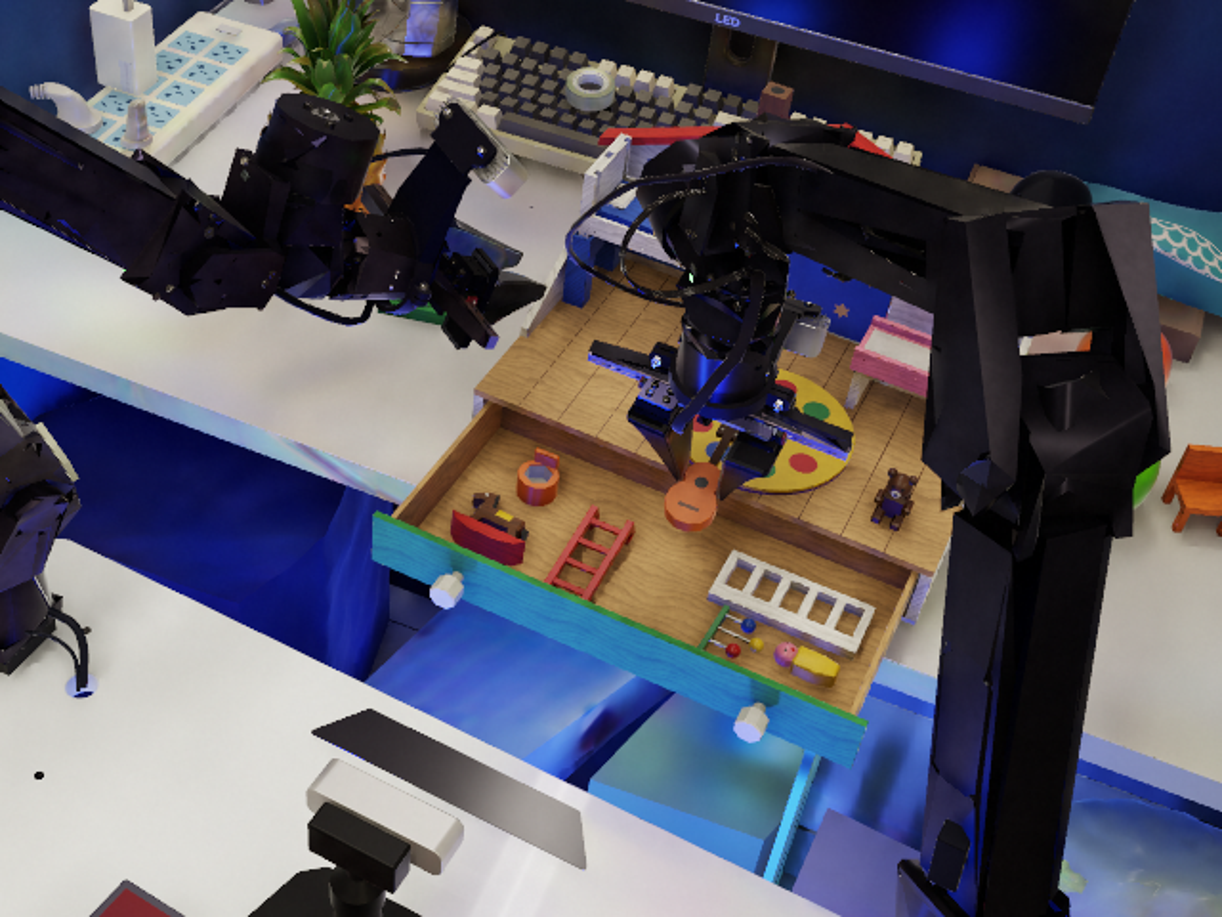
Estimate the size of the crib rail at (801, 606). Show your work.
Real size ≈ 10.3 cm
Edge pixels: (720, 572), (864, 632)
Size in the image = √((864 - 720)² + (632 - 572)²) = 156 px
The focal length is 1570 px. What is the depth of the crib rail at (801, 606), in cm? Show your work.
Depth = focal length × real size / size in the image = 1570 × 10.3 / 156 = 103.7 cm
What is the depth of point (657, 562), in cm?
106.2
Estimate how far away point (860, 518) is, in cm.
105.1
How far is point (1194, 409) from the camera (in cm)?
126.8
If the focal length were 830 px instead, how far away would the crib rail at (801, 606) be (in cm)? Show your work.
Depth = focal length × real size / size in the image = 830 × 10.3 / 156 = 54.8 cm
